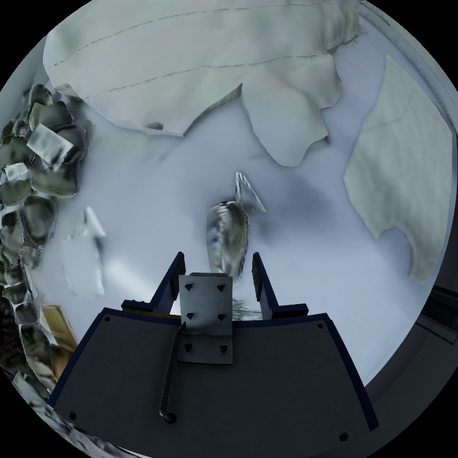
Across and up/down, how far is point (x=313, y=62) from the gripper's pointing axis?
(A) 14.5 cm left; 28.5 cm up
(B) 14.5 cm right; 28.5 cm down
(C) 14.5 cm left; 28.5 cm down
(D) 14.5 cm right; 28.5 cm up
(D)
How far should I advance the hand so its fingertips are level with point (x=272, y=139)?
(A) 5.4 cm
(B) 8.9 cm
(B)
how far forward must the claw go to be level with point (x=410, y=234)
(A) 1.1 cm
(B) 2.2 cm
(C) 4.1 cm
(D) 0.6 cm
(C)
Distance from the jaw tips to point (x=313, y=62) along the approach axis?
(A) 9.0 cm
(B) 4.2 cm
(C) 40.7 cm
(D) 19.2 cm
(A)
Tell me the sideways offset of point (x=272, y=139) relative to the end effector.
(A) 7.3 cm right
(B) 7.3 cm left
(A)
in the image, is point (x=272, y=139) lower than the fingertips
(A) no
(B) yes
(A)
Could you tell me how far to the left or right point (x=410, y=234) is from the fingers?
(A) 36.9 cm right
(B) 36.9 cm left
(A)
